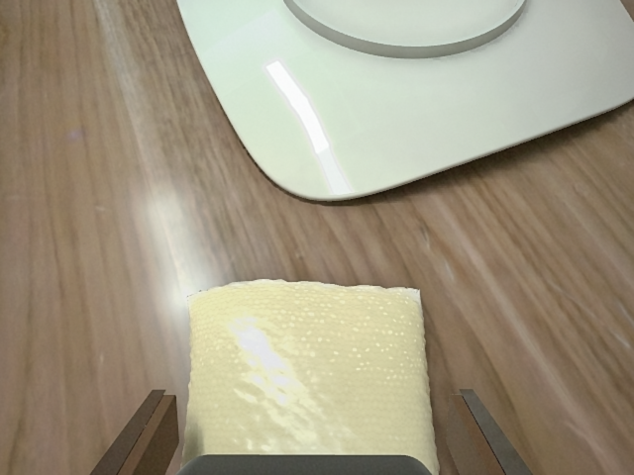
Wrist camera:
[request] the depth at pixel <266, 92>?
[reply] 20.6 cm.
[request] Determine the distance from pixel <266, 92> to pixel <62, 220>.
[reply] 9.9 cm.
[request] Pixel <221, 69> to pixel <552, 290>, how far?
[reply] 16.5 cm.
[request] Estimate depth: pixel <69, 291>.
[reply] 17.7 cm.
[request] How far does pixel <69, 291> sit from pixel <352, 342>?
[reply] 10.7 cm.
